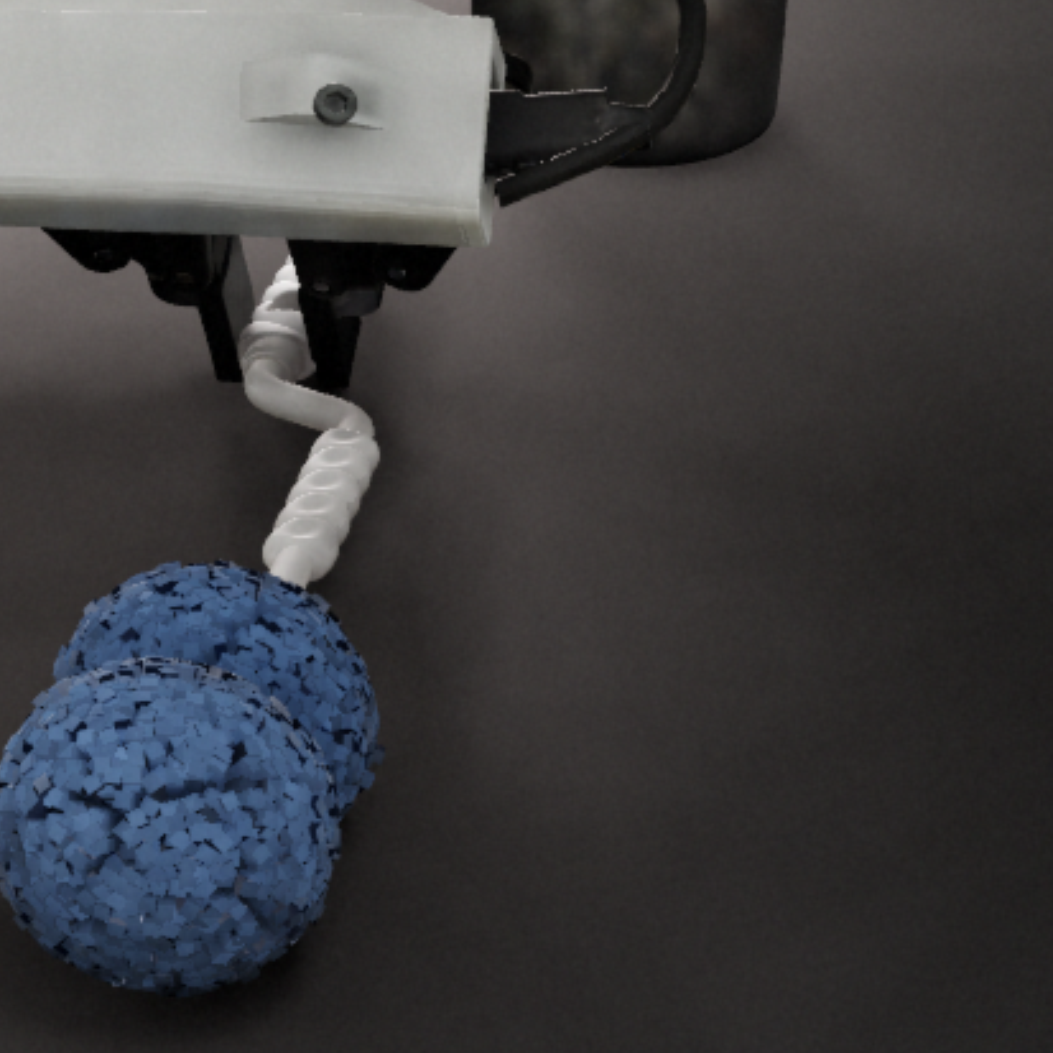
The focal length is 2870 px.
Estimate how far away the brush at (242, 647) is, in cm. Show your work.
Real size ~ 5.4 cm
Endpoints: (127, 581), (379, 726)
Apparent size = sqrt((379 - 127)**2 + (726 - 581)**2) = 291 px
Depth = focal length * real size / apparent size = 2870 * 5.4 / 291 = 53.3 cm
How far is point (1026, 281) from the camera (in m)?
0.784
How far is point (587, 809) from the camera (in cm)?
57.5
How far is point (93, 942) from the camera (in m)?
0.493
